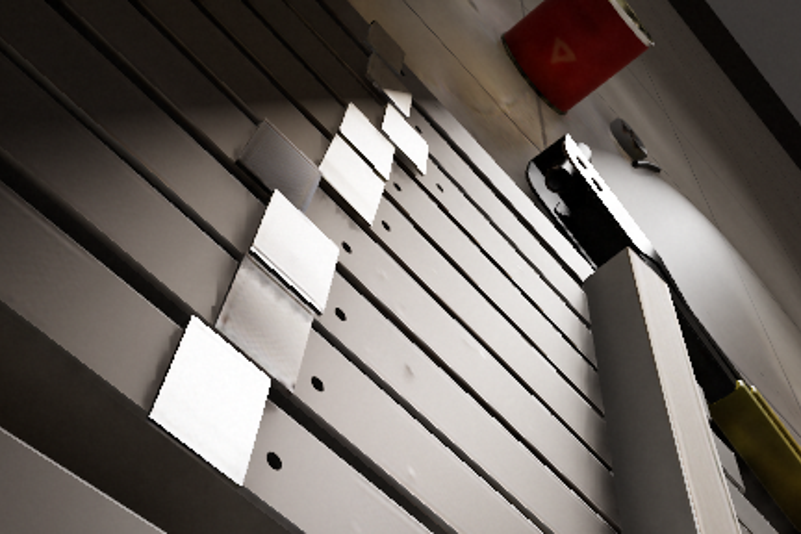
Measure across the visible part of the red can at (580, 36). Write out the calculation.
Actual size ≈ 7.1 cm
Edges: (525, 81), (615, 9)
Size in pixels = √((615 - 525)² + (81 - 9)²) = 115 px
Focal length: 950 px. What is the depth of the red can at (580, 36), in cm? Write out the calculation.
Depth = focal length × actual size / size in pixels = 950 × 7.1 / 115 = 58.7 cm
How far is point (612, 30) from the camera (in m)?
0.598
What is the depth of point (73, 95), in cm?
17.4
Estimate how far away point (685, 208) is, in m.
0.832
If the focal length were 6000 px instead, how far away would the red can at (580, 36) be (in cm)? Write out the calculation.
Depth = focal length × actual size / size in pixels = 6000 × 7.1 / 115 = 370.4 cm
